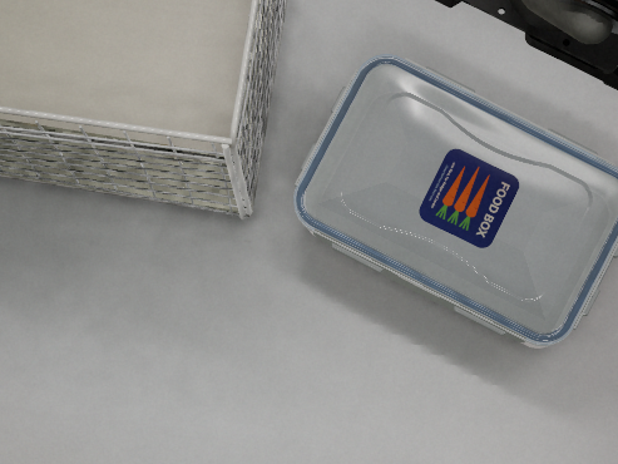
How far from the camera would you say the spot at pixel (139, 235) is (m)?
2.1 metres
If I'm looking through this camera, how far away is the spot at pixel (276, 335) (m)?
2.0 metres
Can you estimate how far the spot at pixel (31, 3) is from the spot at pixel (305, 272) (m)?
0.3 metres
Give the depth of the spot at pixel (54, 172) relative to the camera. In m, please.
2.1 metres
